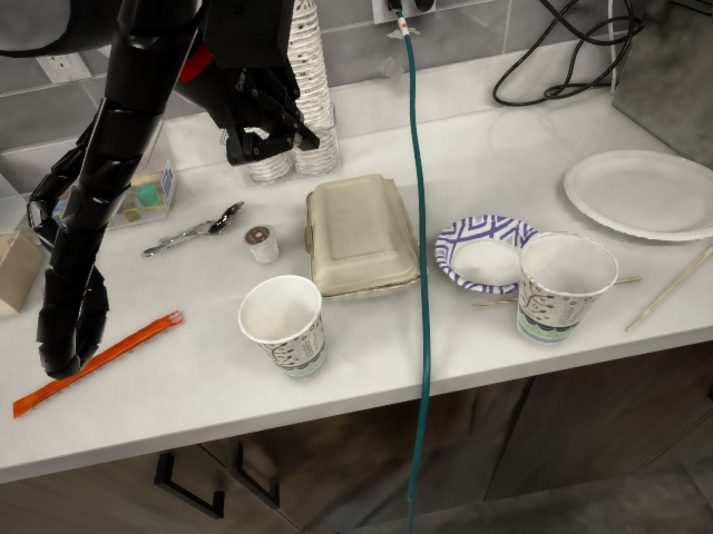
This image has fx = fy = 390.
Need depth of the blue patterned paper bowl near column 476, row 266 from the camera. In metres, please. Roughly is fine. Digits only.
0.56
Going by depth from the camera, is the spot at column 460, row 237 the nearer one relative to the patterned paper cup near column 559, row 285?
Nope
Q: distance between the spot at column 86, row 267 and the wooden chopstick near column 710, row 250? In metres, please. Roughly is fine. Digits only.
0.69
For this image, determine the depth of the spot at column 86, row 267. In metres, please. Roughly is fine. Digits only.
0.12
From where the camera stands, is the wooden chopstick near column 710, row 250 or the spot at column 81, row 28 closer?
spot at column 81, row 28
Which is the closer of the two, the white paper plate near column 680, row 213 or the beige takeout container near column 360, row 263?
beige takeout container
How far off is the spot at column 196, row 429 from whoever took this picture? In metres, please. Roughly is fine. Digits only.
0.45
